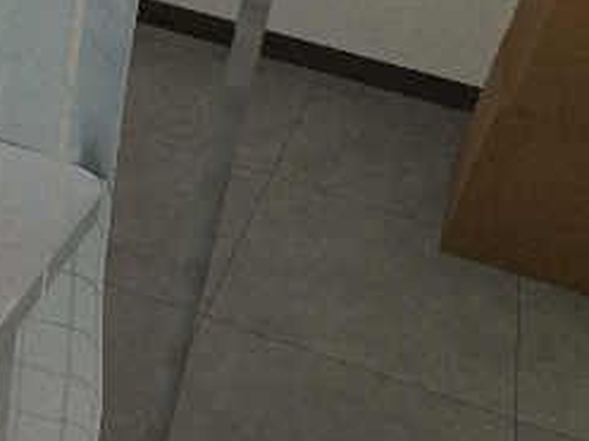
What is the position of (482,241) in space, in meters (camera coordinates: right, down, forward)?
(0.406, 0.050, 2.186)

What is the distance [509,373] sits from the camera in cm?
190.8

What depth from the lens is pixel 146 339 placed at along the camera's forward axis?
172.3 cm

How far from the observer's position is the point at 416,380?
1820mm

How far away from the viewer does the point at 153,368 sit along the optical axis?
166.4 cm

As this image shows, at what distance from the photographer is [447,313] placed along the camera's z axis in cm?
202.5

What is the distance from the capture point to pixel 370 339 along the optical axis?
1889mm

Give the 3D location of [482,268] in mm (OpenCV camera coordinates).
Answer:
(411, 109, 2205)

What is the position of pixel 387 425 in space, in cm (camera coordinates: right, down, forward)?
(15.9, 36.2, 169.6)

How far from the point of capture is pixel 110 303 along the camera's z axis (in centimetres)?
178.2

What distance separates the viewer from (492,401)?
5.981 ft

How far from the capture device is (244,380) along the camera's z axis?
1.70 m
